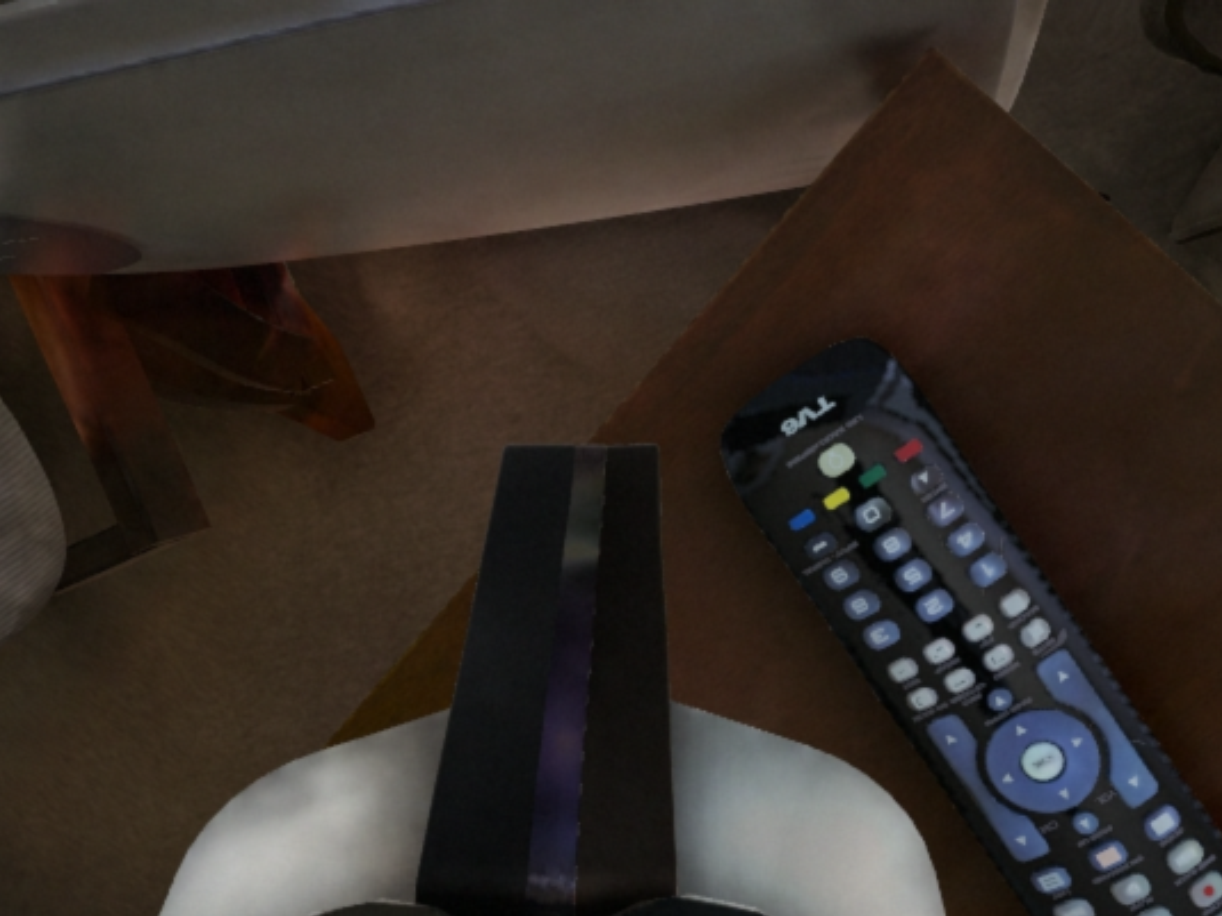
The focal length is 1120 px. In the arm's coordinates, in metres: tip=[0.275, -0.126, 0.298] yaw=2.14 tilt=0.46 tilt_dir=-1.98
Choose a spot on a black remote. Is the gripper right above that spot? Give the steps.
Black remote: at (1168, 908)
Spot straight below the gripper: (844, 335)
Offset right in the picture ≈ 0.081 m
Offset up in the picture ≈ -0.128 m
Picture right, in the arm's axes = (cos(yaw), sin(yaw)) = (cos(2.14), sin(2.14)) = (-0.539, 0.842)
Picture up, in the arm's axes = (-sin(yaw), cos(yaw)) = (-0.842, -0.539)
Move = offset right × picture right + offset up × picture up = 0.081 × (-0.539, 0.842) + (-0.128) × (-0.842, -0.539) = (0.064, 0.137) m
Goal = tip + move = (0.275, -0.126) + (0.064, 0.137) = (0.339, 0.011) m
Length of the move = √(0.064² + 0.137²) = 0.151 m
Lined up (within 0.02 m)? 0.151 ≥ 0.02, so no
